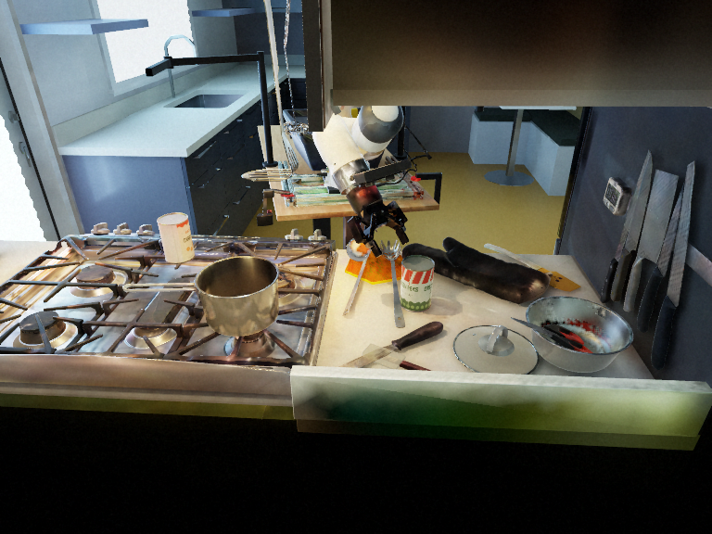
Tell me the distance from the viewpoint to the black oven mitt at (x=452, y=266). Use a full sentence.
Along the camera's viewing axis, the black oven mitt at (x=452, y=266) is 1.24 meters out.

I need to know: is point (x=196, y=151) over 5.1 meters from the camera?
nope

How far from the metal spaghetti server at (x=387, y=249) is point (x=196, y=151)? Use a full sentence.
Taking depth into account, point (x=196, y=151) and the metal spaghetti server at (x=387, y=249) are 1.55 meters apart.

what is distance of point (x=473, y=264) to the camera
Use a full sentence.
From where the picture was taken, point (x=473, y=264) is about 1.25 meters away.

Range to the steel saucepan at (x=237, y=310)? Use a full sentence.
Seen from the camera, the steel saucepan at (x=237, y=310) lies at a depth of 0.94 meters.

